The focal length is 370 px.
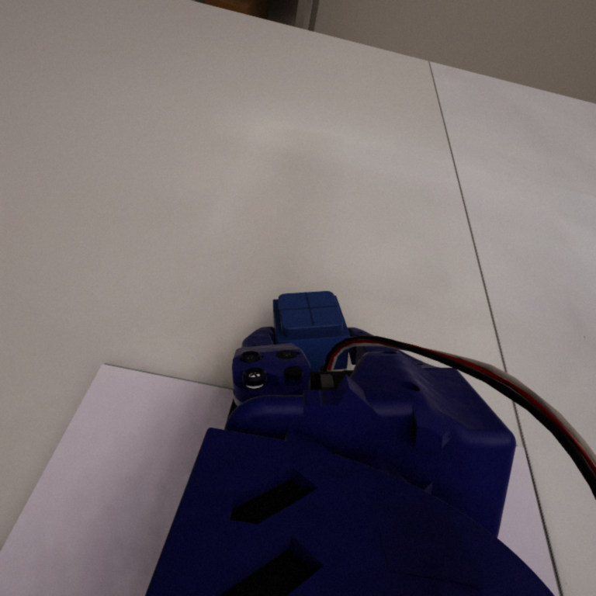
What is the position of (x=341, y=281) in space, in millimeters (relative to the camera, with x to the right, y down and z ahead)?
(28, -11, 238)

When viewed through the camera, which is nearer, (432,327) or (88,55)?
(432,327)

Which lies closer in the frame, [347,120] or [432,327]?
[432,327]

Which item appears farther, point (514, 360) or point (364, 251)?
point (364, 251)

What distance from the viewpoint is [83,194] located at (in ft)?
0.805

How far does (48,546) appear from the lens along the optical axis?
0.131 metres

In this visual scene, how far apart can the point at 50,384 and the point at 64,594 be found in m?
0.081

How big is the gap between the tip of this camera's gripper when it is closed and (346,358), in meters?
0.024

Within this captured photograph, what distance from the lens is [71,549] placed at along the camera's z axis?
13.1cm

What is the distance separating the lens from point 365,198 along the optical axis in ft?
0.979

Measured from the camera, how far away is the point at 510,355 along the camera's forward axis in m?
0.225

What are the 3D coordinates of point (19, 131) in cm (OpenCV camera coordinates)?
(-20.6, -12.3, 27.4)

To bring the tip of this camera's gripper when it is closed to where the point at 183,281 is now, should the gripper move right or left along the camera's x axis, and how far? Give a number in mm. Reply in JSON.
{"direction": "left", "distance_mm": 72}

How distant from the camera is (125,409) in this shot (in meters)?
0.164

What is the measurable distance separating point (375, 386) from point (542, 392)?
17.9 cm

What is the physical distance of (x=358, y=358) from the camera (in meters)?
0.155

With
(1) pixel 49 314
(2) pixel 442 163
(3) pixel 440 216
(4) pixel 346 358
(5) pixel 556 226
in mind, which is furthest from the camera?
(2) pixel 442 163

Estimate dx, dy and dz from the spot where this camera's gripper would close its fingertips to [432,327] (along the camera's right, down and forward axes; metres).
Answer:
(0.077, 0.001, 0.048)

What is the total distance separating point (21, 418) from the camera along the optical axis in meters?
0.157

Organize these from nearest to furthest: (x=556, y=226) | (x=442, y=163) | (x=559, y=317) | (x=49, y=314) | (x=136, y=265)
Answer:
(x=49, y=314) < (x=136, y=265) < (x=559, y=317) < (x=556, y=226) < (x=442, y=163)

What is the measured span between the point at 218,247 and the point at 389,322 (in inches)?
4.59

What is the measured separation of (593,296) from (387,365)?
0.263 m

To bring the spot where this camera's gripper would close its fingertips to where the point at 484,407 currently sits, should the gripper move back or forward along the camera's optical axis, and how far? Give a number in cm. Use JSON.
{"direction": "back", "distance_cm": 9.0}

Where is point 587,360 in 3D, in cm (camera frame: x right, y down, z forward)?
(18.2, 3.9, 23.3)

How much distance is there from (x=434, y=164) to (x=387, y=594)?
1.199 feet

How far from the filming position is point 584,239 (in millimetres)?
317
